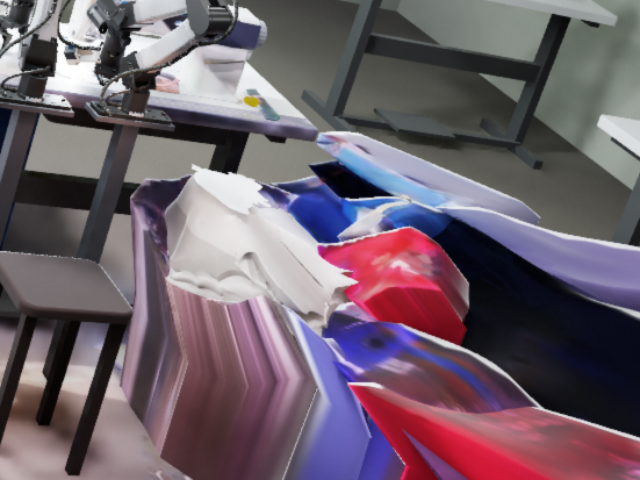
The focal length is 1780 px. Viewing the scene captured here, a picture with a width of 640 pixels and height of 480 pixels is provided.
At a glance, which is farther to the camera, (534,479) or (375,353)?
(375,353)

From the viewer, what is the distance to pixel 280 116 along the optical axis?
4738 mm

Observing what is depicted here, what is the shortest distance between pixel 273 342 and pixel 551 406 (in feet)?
2.213

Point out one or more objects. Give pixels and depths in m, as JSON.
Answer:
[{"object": "striped mauve block", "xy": [182, 380], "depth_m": 4.348}, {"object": "crumpled white cloth", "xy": [289, 273], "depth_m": 4.288}, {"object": "stool", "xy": [57, 289], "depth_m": 4.049}]

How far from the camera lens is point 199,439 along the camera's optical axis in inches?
171.15

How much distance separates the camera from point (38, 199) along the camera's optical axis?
15.668 ft

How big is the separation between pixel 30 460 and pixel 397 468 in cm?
88.1

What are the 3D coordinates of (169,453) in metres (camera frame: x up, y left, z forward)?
(-0.528, 0.373, 4.407)

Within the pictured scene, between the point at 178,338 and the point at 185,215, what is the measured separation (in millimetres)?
309

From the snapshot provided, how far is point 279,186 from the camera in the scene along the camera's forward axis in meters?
4.749

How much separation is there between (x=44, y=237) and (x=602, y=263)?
5.687 feet

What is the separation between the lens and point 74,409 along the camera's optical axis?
4508mm

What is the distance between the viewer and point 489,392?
412.3cm

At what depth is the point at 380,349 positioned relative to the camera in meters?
4.192

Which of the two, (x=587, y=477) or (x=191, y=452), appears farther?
(x=191, y=452)

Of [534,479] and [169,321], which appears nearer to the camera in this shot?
[534,479]

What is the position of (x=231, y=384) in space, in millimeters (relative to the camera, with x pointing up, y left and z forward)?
(-345, 211, 4267)

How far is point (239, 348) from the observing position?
13.923 feet
